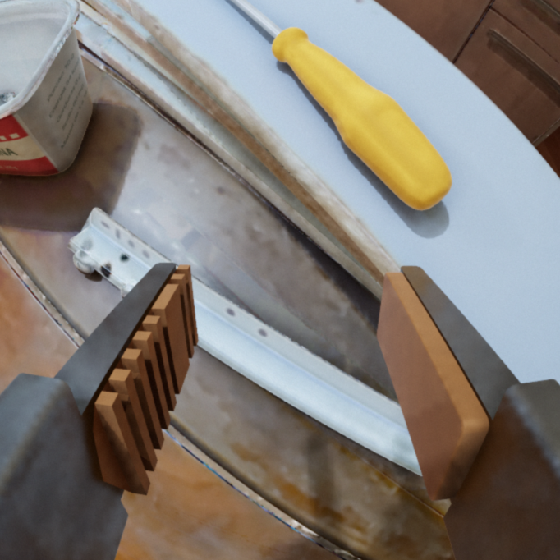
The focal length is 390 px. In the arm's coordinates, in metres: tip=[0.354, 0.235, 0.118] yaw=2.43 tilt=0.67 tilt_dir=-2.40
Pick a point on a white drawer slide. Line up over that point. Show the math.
White drawer slide: pixel (296, 375)
Spot straight below the gripper: (263, 344)
Error right in the image ≈ 0.017 m
Error up in the image ≈ -0.015 m
Image right, in the arm's axes = (cos(yaw), sin(yaw)) = (cos(2.43), sin(2.43)) = (-0.757, 0.653)
Image up, in the arm's axes = (-sin(yaw), cos(yaw)) = (-0.653, -0.757)
Move = error right × image right + error up × image up = 0.017 × (-0.757, 0.653) + (-0.015) × (-0.653, -0.757) = (-0.003, 0.022) m
Goal = tip + move = (0.354, 0.235) + (-0.003, 0.022) = (0.351, 0.257) m
Length of the move = √((-0.003)² + 0.022²) = 0.022 m
Lined up to begin with (within 0.02 m)? 0.022 ≥ 0.02, so no
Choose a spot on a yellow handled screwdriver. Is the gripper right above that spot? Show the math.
Yellow handled screwdriver: pixel (398, 144)
Spot straight below the gripper: (263, 344)
Error right in the image ≈ 0.038 m
Error up in the image ≈ 0.057 m
Image right, in the arm's axes = (cos(yaw), sin(yaw)) = (cos(2.43), sin(2.43)) = (-0.757, 0.653)
Image up, in the arm's axes = (-sin(yaw), cos(yaw)) = (-0.653, -0.757)
Move = error right × image right + error up × image up = 0.038 × (-0.757, 0.653) + 0.057 × (-0.653, -0.757) = (-0.066, -0.018) m
Goal = tip + move = (0.354, 0.235) + (-0.066, -0.018) = (0.288, 0.217) m
Length of the move = √((-0.066)² + (-0.018)²) = 0.068 m
Lined up (within 0.02 m)? 0.068 ≥ 0.02, so no
